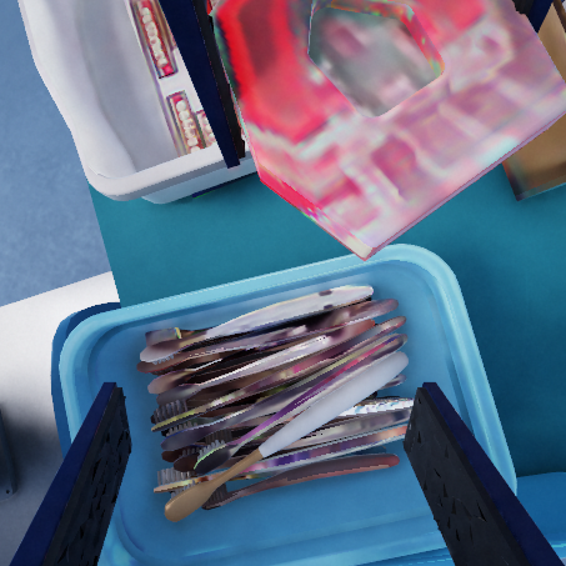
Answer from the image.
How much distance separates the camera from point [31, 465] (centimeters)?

The camera is 70.4 cm from point [31, 465].

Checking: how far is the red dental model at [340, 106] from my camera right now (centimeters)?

The red dental model at [340, 106] sits about 9.0 cm away.

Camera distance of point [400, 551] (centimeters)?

Somewhere near 21.8 cm.

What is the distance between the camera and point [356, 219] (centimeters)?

Roughly 8.5 cm from the viewpoint.

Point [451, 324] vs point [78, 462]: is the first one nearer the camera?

No

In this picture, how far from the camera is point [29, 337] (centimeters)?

Point [29, 337] sits about 71.2 cm away.

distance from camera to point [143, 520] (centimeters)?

Looks like 24.9 cm.

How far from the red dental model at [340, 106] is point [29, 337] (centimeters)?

roughly 81.1 cm

